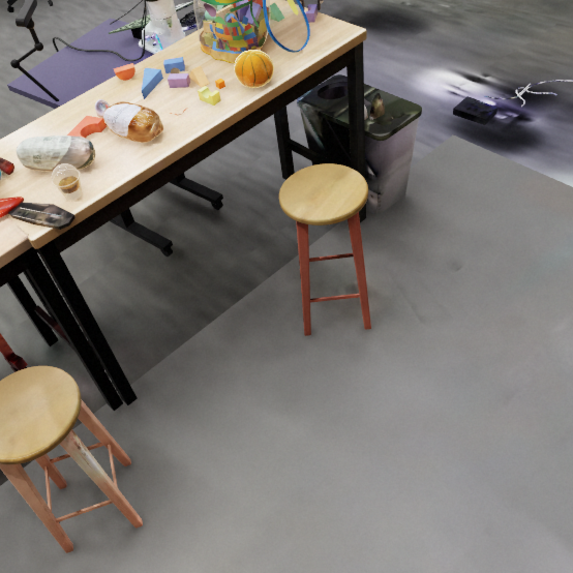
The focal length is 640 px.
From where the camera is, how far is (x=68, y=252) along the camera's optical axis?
3.383 m

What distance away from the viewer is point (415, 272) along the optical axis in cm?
300.1

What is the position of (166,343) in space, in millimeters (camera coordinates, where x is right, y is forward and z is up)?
(-548, 2885, -261)

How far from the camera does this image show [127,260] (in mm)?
3290

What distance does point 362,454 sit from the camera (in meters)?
2.414

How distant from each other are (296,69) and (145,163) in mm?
698

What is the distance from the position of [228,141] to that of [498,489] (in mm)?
1566

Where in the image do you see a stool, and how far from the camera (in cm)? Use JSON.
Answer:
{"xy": [30, 428], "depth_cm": 184.9}

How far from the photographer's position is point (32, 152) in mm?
2072

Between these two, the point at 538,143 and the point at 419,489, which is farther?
the point at 538,143

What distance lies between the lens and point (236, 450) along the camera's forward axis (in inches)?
97.78

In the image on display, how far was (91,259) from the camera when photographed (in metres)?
3.329

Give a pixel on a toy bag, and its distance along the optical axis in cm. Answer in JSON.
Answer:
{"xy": [213, 12], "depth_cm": 235.9}

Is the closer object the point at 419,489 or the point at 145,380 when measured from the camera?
the point at 419,489

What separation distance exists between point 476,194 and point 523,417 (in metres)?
1.293

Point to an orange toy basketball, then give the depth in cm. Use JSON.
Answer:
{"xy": [250, 72], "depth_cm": 227.0}

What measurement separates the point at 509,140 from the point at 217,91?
195.8 centimetres

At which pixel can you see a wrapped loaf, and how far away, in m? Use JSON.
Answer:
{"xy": [81, 150], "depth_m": 2.056}

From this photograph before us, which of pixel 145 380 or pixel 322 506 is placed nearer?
pixel 322 506

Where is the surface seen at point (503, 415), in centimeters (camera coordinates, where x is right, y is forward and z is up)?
(82.5, 246.0, -49.1)

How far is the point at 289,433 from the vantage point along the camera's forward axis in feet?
8.225
